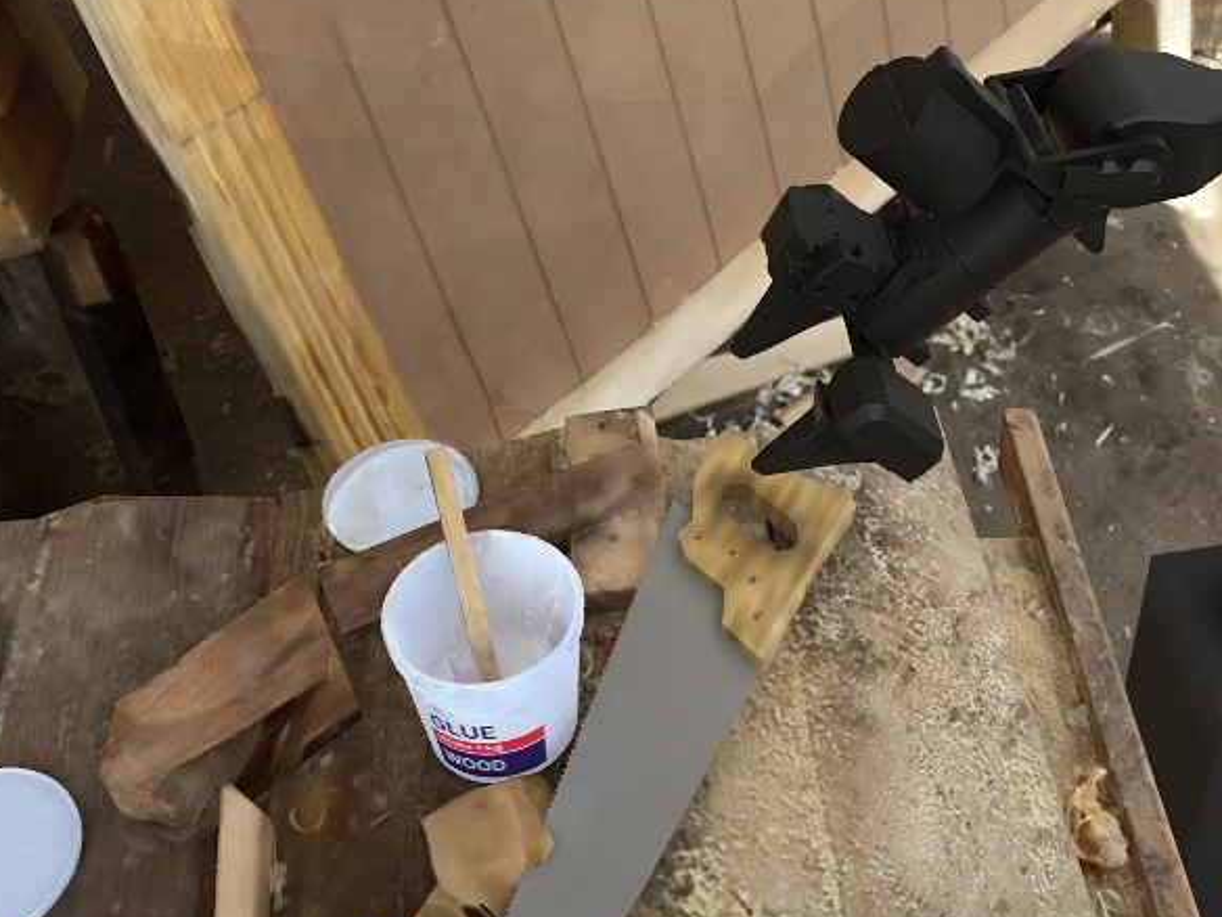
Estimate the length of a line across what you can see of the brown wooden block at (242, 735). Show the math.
Actual size ≈ 10.1 cm
Edges: (184, 653), (275, 782)
Size in the image = √((275 - 184)² + (782 - 653)²) = 158 px
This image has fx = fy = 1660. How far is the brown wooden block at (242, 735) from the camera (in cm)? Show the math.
Distance = focal length · actual size / size in the image = 1660 · 10.1 / 158 = 106.1 cm
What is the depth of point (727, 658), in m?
1.09
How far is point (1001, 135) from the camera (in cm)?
80.4
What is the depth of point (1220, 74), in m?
0.83
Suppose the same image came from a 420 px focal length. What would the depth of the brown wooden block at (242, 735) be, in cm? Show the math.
Distance = focal length · actual size / size in the image = 420 · 10.1 / 158 = 26.8 cm
